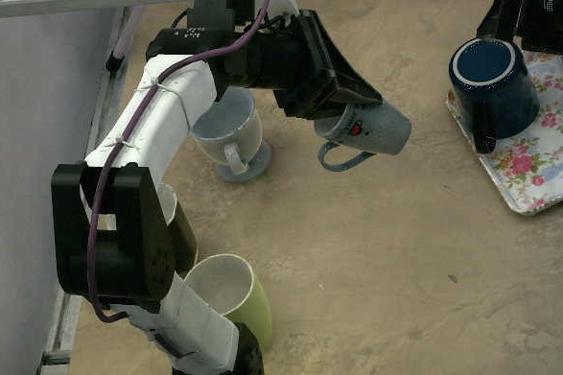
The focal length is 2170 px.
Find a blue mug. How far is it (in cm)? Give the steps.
Position in the image: (477, 76)
Edges: (471, 39), (513, 136)
Size in pixels = sqrt((513 - 471)^2 + (136 - 39)^2) = 106 px
Real size ≈ 11.7 cm
Distance from the camera = focal length * real size / size in pixels = 2170 * 11.7 / 106 = 239.5 cm
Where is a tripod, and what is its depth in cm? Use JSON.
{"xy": [131, 23], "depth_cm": 264.3}
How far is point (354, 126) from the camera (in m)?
2.269
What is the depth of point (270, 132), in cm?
254.0
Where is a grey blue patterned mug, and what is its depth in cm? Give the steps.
Position in the image: (377, 135)
Edges: (325, 143), (408, 118)
Size in pixels = sqrt((408 - 325)^2 + (143 - 118)^2) = 87 px
Real size ≈ 9.2 cm
Distance from the camera = focal length * real size / size in pixels = 2170 * 9.2 / 87 = 229.5 cm
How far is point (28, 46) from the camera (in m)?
2.570
